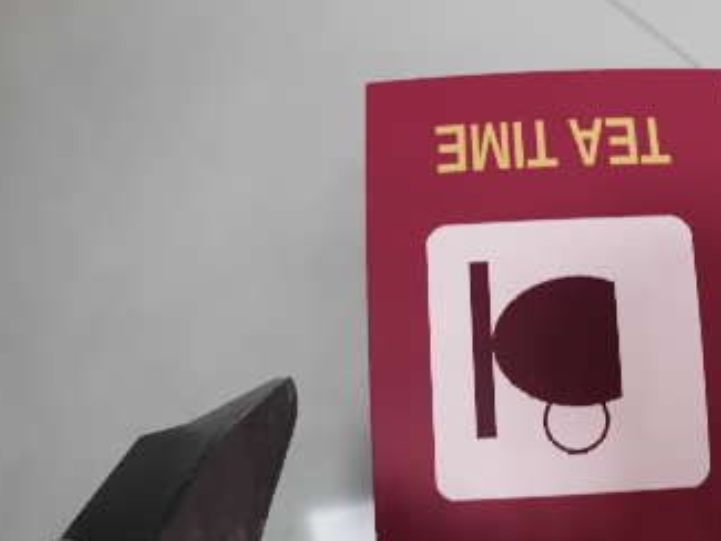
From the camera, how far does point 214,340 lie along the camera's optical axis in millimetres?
210

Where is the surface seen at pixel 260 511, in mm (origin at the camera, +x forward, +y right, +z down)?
(110, -15, 34)

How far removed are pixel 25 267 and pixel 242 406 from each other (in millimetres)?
145

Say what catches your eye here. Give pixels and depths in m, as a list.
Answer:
- dark red box (586, 280): 0.117 m

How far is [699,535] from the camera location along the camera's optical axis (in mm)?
105

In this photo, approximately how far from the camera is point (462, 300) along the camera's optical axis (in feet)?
0.39

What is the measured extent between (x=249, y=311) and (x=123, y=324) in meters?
0.04

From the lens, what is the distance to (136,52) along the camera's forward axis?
238 mm

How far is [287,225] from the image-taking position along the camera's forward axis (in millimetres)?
214

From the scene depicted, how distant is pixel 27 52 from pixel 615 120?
206 millimetres

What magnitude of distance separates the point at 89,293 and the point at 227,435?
0.448 ft

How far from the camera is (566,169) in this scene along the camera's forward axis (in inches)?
4.80

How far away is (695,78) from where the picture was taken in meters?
0.12

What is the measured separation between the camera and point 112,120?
234 millimetres

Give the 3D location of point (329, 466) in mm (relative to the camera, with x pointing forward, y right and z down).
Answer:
(196, -8, 50)
